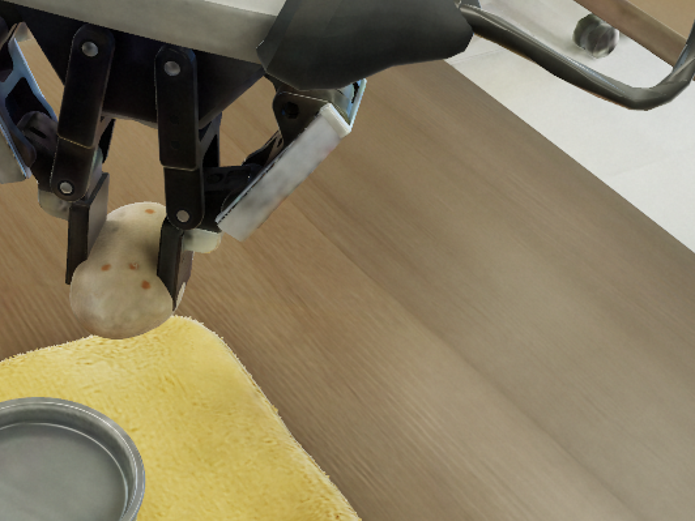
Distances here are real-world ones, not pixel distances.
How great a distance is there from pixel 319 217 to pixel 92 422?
0.832 feet

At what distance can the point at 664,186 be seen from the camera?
6.663 feet

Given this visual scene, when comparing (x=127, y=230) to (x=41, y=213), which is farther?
(x=41, y=213)

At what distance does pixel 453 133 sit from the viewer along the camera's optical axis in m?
0.748

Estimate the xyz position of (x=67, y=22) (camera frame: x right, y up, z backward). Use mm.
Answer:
(-84, 71, -397)

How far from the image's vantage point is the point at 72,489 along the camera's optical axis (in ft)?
1.388

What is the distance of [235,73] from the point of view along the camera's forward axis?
1.304ft

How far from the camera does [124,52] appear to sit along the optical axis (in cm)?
40.0

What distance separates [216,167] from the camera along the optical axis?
0.441 meters

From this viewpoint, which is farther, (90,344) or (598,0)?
(598,0)

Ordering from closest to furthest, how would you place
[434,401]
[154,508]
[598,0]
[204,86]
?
[204,86], [154,508], [434,401], [598,0]

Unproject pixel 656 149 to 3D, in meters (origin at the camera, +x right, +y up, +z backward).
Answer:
(0.468, 0.170, -2.106)

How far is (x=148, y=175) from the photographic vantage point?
2.219 feet

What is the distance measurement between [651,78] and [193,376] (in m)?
1.866

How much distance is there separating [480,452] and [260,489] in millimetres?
109

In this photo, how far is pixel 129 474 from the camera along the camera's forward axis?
1.403 ft

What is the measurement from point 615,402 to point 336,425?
126 mm

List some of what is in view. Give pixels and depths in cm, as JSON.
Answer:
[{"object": "beige oval toy", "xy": [113, 267], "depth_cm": 44.6}]
